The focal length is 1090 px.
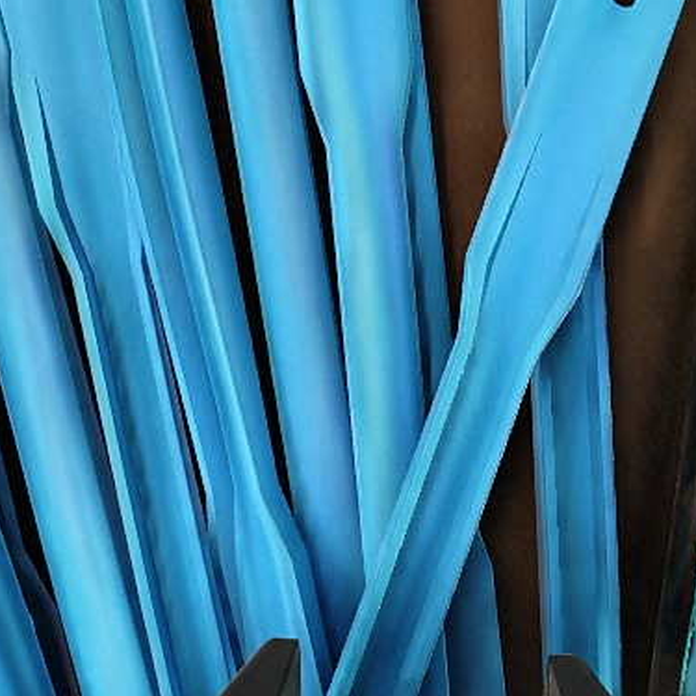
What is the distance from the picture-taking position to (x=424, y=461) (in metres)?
0.112

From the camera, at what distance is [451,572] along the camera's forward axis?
11.3cm

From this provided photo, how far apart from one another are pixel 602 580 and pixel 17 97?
0.281 ft

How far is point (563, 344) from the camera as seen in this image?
127mm

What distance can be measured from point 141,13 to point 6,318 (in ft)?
0.118

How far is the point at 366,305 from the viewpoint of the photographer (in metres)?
0.116

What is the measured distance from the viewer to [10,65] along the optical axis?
0.397 ft

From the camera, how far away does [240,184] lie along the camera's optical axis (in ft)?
0.416

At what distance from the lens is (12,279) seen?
0.121m

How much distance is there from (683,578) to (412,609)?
0.033m

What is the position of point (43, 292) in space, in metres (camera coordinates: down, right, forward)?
(-0.006, -0.034, 0.122)

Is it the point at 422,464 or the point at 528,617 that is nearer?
the point at 422,464

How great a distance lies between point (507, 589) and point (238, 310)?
0.047 meters

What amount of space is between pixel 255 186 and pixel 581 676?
6.1cm

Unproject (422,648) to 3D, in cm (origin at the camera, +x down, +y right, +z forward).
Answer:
(3.1, 0.8, 11.3)

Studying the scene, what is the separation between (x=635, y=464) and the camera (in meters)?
0.131

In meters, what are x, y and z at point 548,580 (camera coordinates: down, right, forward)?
(0.026, 0.023, 0.125)

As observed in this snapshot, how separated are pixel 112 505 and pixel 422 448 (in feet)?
0.125

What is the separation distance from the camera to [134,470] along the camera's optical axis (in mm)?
126
